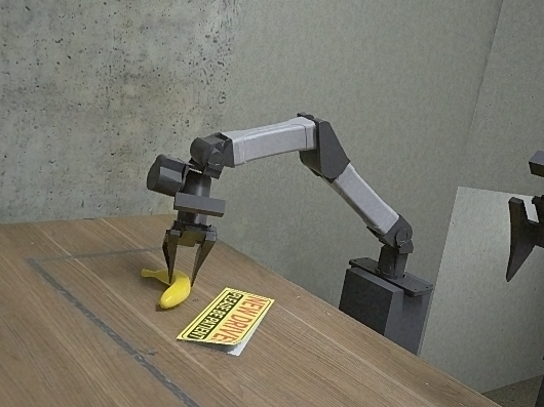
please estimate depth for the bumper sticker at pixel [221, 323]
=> about 4.4 ft
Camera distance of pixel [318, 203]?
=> about 7.4 ft
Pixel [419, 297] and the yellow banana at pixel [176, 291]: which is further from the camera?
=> pixel [419, 297]
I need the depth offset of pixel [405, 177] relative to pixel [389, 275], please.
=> about 2.5 ft
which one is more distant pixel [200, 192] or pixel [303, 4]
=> pixel [303, 4]
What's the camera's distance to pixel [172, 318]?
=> about 4.4 ft
